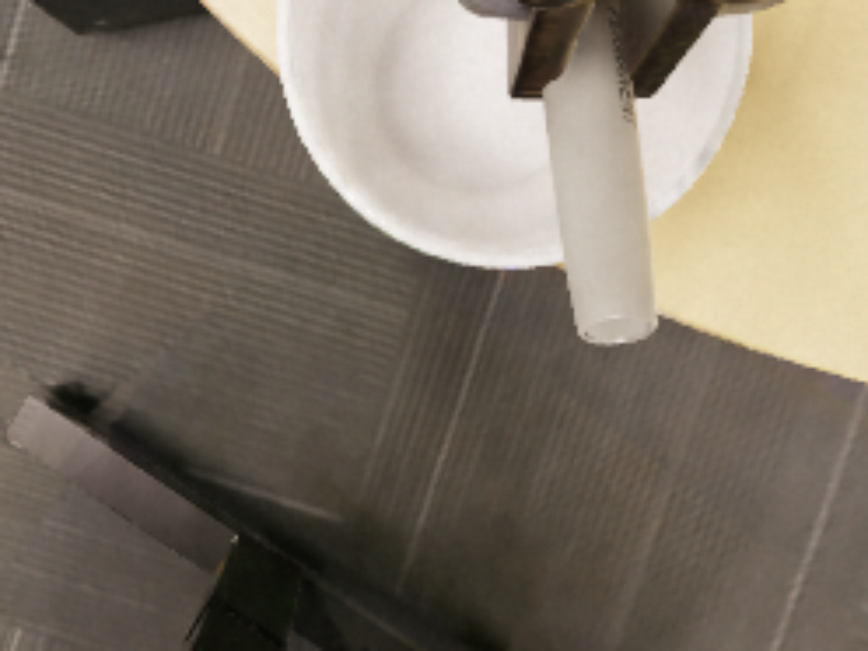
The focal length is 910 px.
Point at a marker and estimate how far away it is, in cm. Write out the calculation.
Position in the image: (607, 243)
Opposite edges: (549, 157), (640, 146)
Span in the image = sqrt((640 - 549)^2 + (157 - 146)^2) = 92 px
Physical span: about 1.4 cm
Depth = focal length * physical span / span in the image = 910 * 1.4 / 92 = 13.8 cm
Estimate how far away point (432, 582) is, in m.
1.066
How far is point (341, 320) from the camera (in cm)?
104.7
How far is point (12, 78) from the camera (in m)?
1.035
